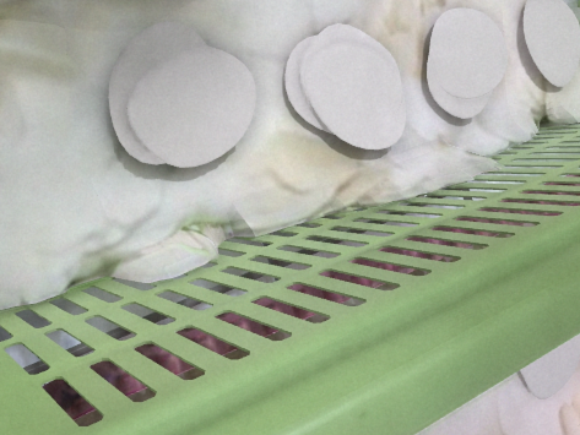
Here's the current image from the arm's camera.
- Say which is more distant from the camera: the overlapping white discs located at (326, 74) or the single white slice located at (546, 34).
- The single white slice
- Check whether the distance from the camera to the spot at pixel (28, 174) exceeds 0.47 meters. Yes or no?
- No
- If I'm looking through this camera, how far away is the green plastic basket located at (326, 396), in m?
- About 0.176 meters
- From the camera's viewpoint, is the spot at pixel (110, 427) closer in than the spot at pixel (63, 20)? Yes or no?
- Yes
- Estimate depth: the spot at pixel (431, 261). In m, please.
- About 0.245 meters
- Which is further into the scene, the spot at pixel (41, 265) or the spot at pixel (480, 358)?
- The spot at pixel (41, 265)
